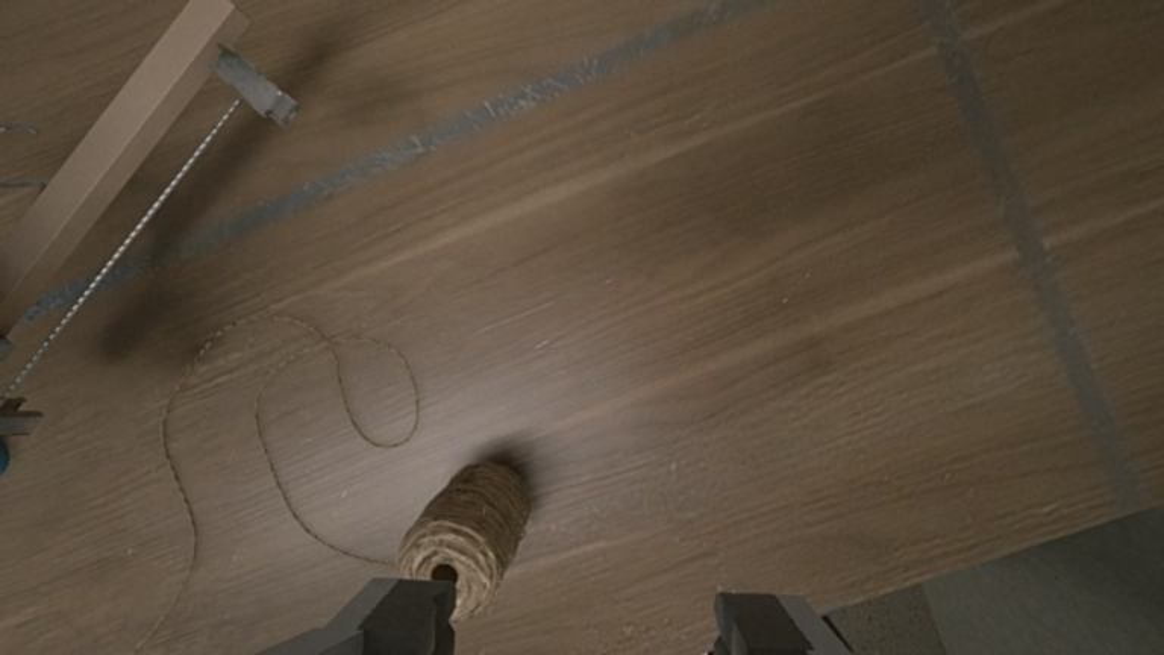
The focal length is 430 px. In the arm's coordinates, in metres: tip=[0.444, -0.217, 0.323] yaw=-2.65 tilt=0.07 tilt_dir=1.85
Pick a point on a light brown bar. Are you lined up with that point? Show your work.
Light brown bar: pixel (65, 222)
Where the gripper would land: (598, 388)
Error right in the image ≈ -0.331 m
Error up in the image ≈ 0.109 m
Image right, in the arm's axes = (cos(yaw), sin(yaw)) = (cos(-2.65), sin(-2.65)) = (-0.882, -0.472)
Image up, in the arm's axes = (-sin(yaw), cos(yaw)) = (0.472, -0.882)
Move = error right × image right + error up × image up = -0.331 × (-0.882, -0.472) + 0.109 × (0.472, -0.882) = (0.343, 0.060) m
Goal = tip + move = (0.444, -0.217) + (0.343, 0.060) = (0.787, -0.157) m
Distance to move = √(0.343² + 0.060²) = 0.348 m
Lined up (within 0.02 m)? 0.348 ≥ 0.02, so no
